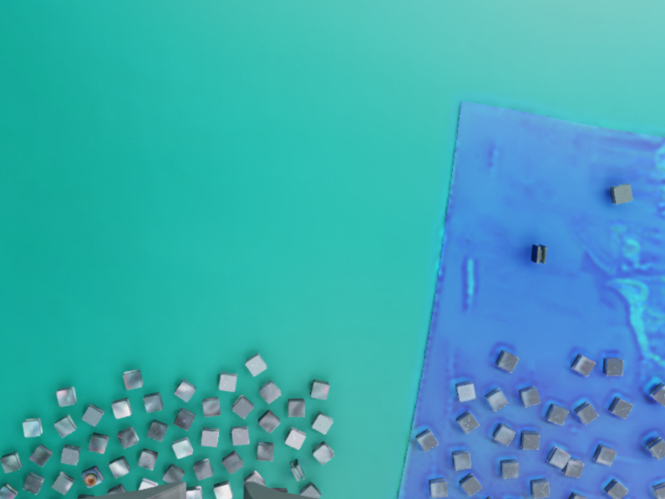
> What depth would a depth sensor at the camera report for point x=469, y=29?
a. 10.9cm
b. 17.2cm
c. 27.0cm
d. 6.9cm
c. 27.0cm
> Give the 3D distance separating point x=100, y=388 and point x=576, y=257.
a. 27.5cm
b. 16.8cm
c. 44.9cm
b. 16.8cm
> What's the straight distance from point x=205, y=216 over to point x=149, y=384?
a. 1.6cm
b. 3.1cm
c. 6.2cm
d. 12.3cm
c. 6.2cm
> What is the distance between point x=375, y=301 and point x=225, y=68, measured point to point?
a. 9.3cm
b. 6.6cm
a. 9.3cm
